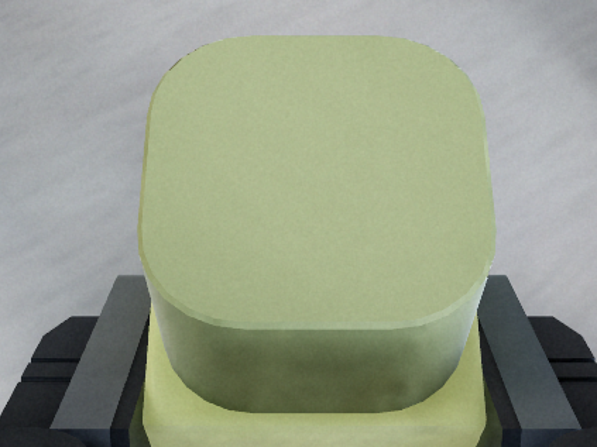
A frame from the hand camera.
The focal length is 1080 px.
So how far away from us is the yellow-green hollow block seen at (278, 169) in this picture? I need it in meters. 0.087 m.
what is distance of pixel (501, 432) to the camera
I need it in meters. 0.090 m.
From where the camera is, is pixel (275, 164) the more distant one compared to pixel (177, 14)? No.
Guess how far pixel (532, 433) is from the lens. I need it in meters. 0.089 m.
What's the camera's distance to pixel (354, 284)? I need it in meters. 0.081 m.
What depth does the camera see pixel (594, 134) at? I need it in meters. 0.170 m.
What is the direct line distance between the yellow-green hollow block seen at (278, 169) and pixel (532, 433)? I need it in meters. 0.030 m.
